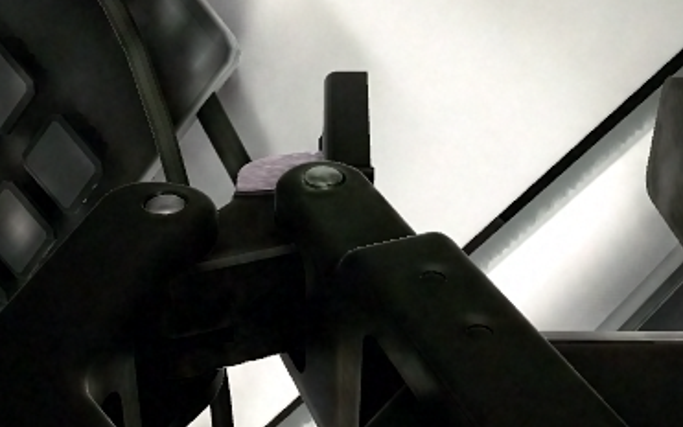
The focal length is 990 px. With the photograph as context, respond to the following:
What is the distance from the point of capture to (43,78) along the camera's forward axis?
20.5 cm

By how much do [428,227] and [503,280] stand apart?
0.02m

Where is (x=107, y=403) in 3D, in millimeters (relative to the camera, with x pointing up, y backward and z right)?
(-19, -101, -24)

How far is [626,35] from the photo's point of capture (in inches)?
9.20

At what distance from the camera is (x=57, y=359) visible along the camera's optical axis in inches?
3.52

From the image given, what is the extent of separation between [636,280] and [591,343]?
0.15 meters

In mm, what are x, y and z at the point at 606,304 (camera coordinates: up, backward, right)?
(-22, -243, 65)

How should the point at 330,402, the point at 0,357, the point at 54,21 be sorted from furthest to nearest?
the point at 54,21 > the point at 330,402 > the point at 0,357

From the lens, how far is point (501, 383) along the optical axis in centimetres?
8.2

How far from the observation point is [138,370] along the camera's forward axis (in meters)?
0.12

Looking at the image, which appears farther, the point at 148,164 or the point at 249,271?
the point at 148,164

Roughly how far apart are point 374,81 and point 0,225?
0.09m

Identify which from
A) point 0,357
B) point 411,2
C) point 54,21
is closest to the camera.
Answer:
point 0,357

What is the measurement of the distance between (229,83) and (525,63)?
70 millimetres

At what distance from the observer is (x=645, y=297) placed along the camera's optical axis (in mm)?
225

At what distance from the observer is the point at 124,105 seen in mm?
205

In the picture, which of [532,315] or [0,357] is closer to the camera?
[0,357]

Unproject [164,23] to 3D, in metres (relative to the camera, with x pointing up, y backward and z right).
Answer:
(0.039, -0.201, -0.036)

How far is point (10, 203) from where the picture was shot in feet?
0.67

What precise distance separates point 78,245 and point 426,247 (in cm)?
3.7

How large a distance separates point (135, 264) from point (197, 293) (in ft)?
0.04

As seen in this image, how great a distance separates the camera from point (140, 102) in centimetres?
20.4

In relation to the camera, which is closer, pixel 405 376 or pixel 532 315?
pixel 405 376
